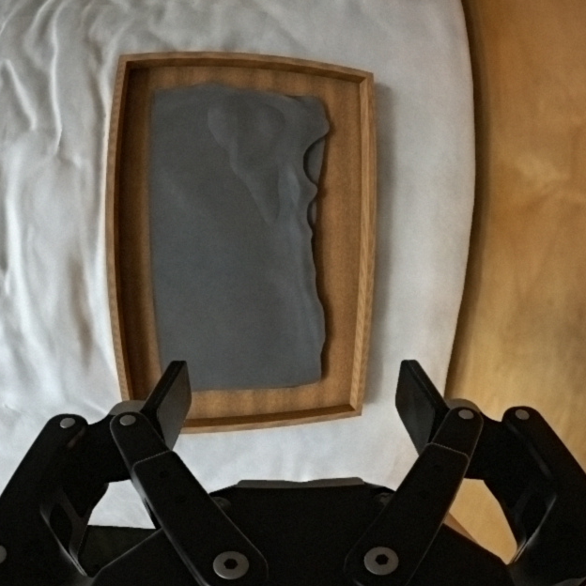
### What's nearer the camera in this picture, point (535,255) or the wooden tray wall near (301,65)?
The wooden tray wall near (301,65) is in front.

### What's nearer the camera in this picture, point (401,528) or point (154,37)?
Point (401,528) is in front.

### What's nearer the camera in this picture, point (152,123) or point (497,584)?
Point (497,584) is in front.

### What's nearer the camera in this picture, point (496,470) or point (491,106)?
Point (496,470) is in front.

